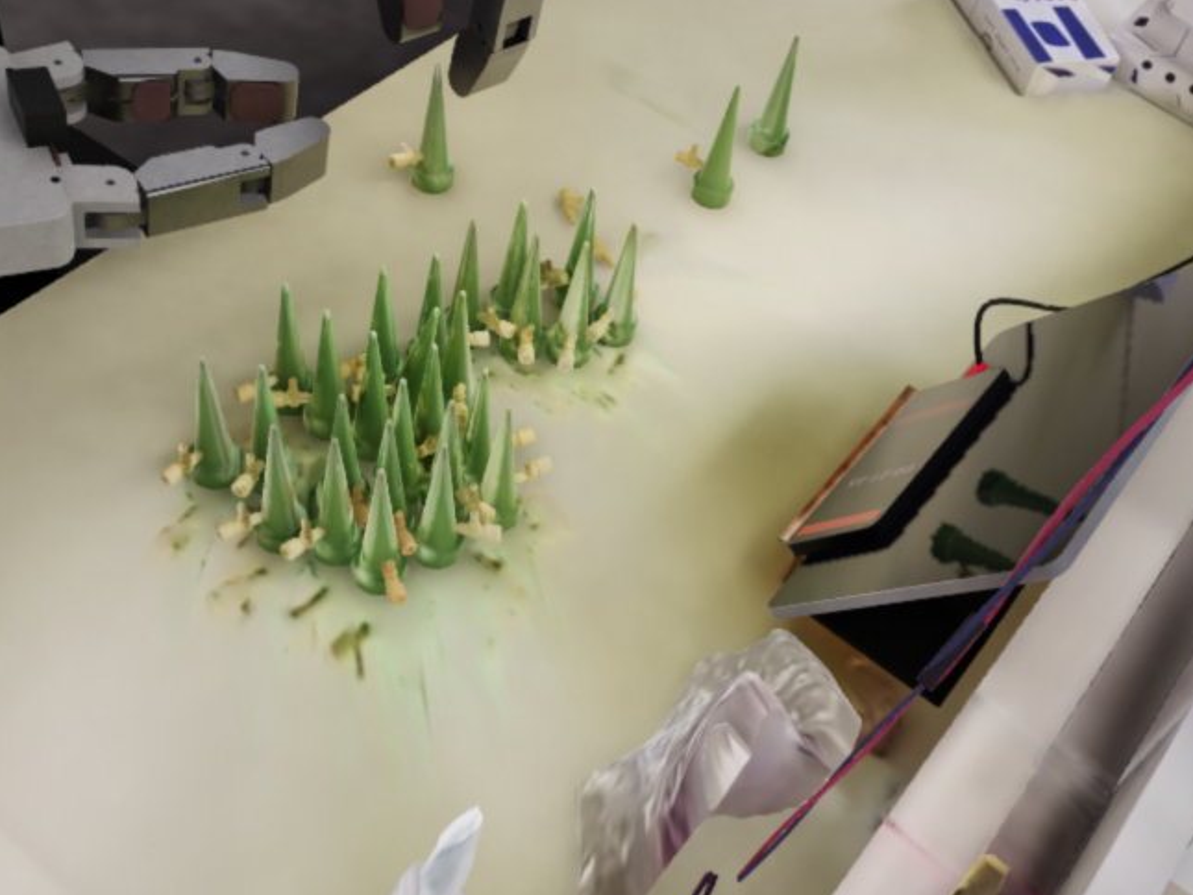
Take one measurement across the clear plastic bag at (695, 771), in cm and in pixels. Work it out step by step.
True span ≈ 15.2 cm
Opposite edges: (580, 855), (831, 675)
Apparent span = sqrt((831 - 580)^2 + (855 - 675)^2) = 309 px
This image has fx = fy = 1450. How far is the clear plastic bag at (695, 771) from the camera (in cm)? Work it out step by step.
Depth = focal length * true span / apparent span = 1450 * 15.2 / 309 = 71.3 cm
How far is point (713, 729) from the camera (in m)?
0.647
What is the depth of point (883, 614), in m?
0.800
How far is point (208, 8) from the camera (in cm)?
219.7
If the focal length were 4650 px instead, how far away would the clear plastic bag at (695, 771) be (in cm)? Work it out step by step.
Depth = focal length * true span / apparent span = 4650 * 15.2 / 309 = 228.7 cm
